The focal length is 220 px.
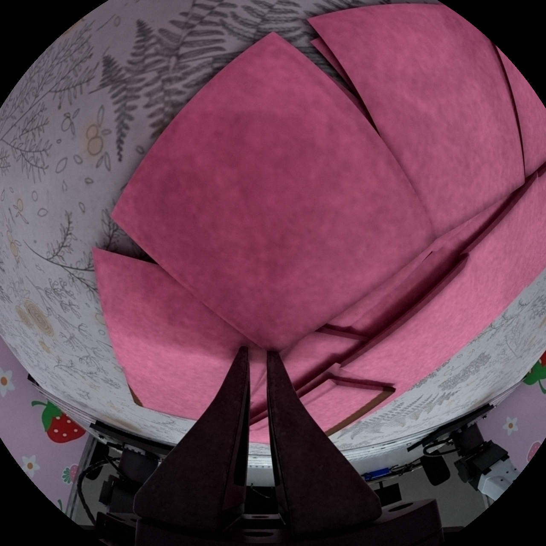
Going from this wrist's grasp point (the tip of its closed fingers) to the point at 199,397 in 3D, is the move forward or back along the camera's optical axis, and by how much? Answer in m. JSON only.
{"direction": "forward", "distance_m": 0.022}

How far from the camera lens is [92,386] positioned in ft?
0.50

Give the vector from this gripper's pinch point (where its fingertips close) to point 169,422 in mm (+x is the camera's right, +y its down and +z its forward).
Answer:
(-101, 117, 77)

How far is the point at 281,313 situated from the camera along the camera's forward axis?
0.258 feet

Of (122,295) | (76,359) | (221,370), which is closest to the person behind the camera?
(122,295)

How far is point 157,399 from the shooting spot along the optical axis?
0.13 meters

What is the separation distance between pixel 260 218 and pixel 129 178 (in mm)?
53

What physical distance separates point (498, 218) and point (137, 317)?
0.17m

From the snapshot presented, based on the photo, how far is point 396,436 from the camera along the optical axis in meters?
0.23

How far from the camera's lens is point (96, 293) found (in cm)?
9.0

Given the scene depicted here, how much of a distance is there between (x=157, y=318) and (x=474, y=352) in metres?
0.24

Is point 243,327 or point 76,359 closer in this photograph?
point 243,327

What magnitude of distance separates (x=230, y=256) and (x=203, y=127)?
0.133ft

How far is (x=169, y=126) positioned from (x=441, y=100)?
0.09 meters

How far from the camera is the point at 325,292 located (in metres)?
0.07

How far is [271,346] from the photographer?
0.286 ft

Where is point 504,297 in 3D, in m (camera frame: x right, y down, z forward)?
(0.148, 0.015, 0.084)

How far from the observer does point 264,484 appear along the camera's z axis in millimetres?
518

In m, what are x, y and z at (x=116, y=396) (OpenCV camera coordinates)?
(-0.155, 0.122, 0.155)

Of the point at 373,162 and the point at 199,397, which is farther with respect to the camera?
the point at 199,397

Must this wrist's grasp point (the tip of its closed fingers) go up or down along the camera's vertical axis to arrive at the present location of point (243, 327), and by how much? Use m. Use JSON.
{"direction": "up", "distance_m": 0.017}

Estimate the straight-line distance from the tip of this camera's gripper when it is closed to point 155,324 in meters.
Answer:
0.05

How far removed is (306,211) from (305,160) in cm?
1.5

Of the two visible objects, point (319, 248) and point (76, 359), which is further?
point (76, 359)

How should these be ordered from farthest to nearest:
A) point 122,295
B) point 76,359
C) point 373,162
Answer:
1. point 76,359
2. point 122,295
3. point 373,162

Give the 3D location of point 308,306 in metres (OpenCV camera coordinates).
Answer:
(0.013, 0.012, 0.077)

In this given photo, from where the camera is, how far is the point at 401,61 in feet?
0.12
